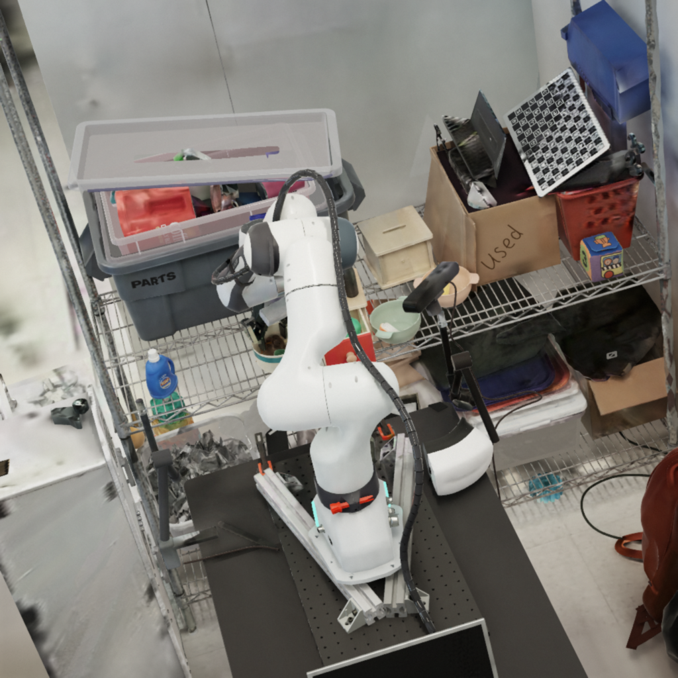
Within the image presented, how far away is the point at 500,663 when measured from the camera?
274.5 cm

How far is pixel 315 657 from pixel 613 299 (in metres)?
1.625

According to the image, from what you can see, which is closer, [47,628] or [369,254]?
[47,628]

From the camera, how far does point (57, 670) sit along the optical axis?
353.6 cm

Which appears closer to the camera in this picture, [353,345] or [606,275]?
[353,345]

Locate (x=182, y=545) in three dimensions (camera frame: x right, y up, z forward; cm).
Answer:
(-31.6, -41.7, 309.5)

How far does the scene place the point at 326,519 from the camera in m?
2.879

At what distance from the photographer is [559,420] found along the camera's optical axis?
3893 mm

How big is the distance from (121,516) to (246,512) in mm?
337

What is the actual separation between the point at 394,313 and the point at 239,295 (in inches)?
19.66

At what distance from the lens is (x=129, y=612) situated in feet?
11.482

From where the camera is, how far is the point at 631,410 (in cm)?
399.8

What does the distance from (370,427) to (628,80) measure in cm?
111.2

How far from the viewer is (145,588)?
3.474 metres

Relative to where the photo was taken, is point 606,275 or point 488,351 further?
point 488,351

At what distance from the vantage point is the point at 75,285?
3.236 m

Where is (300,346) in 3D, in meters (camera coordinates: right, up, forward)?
(-0.069, -0.014, 2.744)
